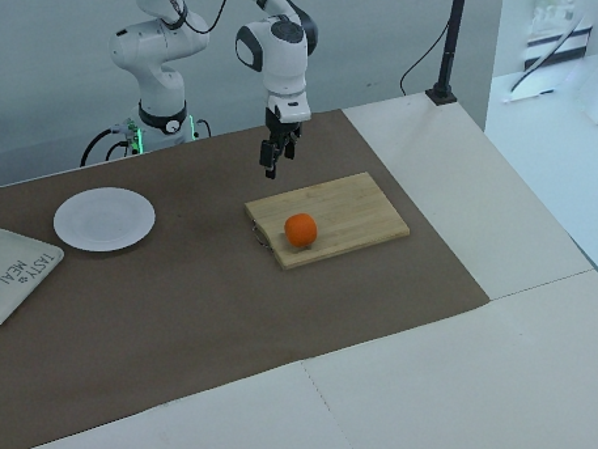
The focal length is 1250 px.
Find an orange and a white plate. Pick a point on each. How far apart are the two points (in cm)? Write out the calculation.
Orange: pixel (299, 232), depth ≈ 280.0 cm
White plate: pixel (121, 227), depth ≈ 286.7 cm
Gap across the image ≈ 41.6 cm
Depth gap = 286.7 - 280.0 = 6.7 cm
Total distance = sqrt(gap across the image^2 + depth gap^2) = sqrt(41.6^2 + 6.7^2) = 42.1 cm
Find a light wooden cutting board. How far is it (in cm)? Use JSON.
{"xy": [357, 197], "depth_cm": 300.6}
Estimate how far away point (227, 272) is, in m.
2.784
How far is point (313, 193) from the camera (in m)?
3.004
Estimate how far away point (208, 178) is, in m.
3.042
